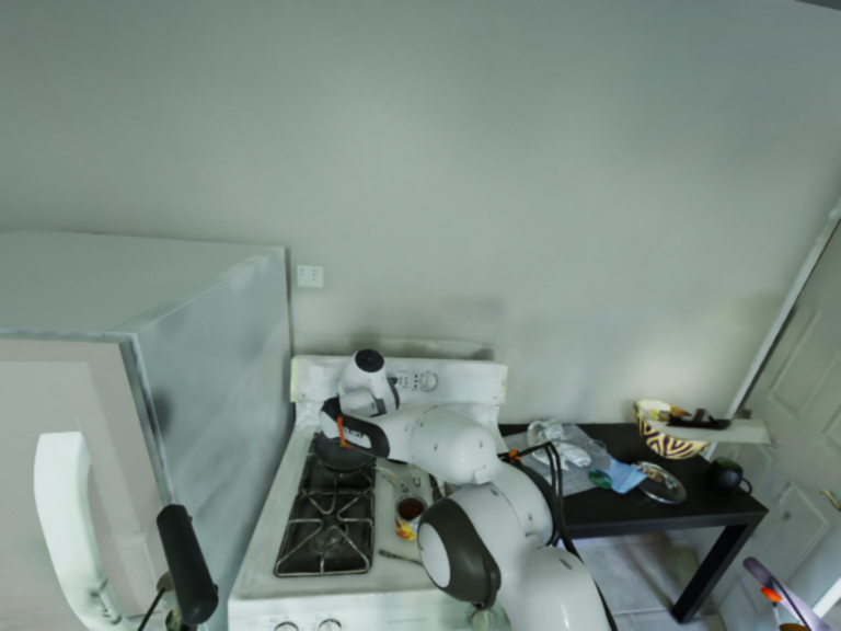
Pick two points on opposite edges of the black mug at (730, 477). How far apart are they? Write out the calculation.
Actual size ≈ 12.6 cm
Opposite edges: (723, 491), (738, 463)
Size in the image = √((738 - 723)² + (491 - 463)²) = 32 px
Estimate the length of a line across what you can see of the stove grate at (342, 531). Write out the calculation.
Actual size ≈ 22.5 cm
Opposite edges: (284, 531), (374, 531)
Size in the image = 374 - 284 = 90 px
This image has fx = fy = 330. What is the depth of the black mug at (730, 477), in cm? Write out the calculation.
Depth = focal length · actual size / size in the image = 330 · 12.6 / 32 = 129.9 cm
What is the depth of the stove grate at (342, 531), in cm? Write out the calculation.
Depth = focal length · actual size / size in the image = 330 · 22.5 / 90 = 82.5 cm
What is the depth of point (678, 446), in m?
1.325
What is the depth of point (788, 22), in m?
1.080
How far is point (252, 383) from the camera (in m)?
0.830
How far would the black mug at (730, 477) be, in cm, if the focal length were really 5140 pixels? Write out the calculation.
Depth = focal length · actual size / size in the image = 5140 · 12.6 / 32 = 2023.9 cm
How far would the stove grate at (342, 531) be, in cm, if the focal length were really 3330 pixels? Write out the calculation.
Depth = focal length · actual size / size in the image = 3330 · 22.5 / 90 = 832.5 cm
